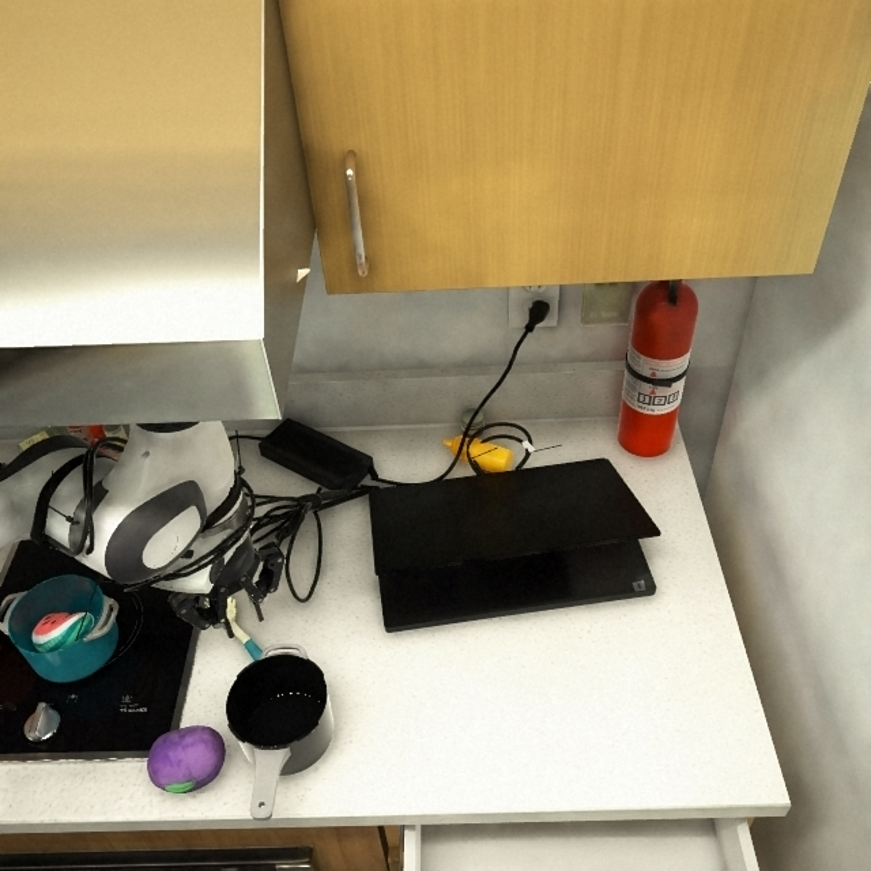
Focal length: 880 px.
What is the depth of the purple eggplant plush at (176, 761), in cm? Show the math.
Actual size ≈ 8.5 cm
Opposite edges: (147, 769), (225, 750)
Size in pixels = √((225 - 147)² + (769 - 750)²) = 80 px
Depth = focal length × actual size / size in pixels = 880 × 8.5 / 80 = 93.5 cm
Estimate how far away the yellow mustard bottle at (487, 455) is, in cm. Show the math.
Actual size ≈ 6.7 cm
Opposite edges: (468, 449), (511, 464)
Size in pixels = √((511 - 468)² + (464 - 449)²) = 46 px
Depth = focal length × actual size / size in pixels = 880 × 6.7 / 46 = 128.2 cm
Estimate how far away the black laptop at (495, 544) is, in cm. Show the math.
Actual size ≈ 35.5 cm
Opposite edges: (374, 561), (654, 523)
Size in pixels = √((654 - 374)² + (561 - 523)²) = 283 px
Depth = focal length × actual size / size in pixels = 880 × 35.5 / 283 = 110.4 cm
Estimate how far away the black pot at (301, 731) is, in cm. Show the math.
Actual size ≈ 10.7 cm
Opposite edges: (238, 741), (332, 716)
Size in pixels = √((332 - 238)² + (741 - 716)²) = 97 px
Depth = focal length × actual size / size in pixels = 880 × 10.7 / 97 = 97.1 cm
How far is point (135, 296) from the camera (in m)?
0.56
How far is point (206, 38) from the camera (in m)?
0.59
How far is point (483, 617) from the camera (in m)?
1.13
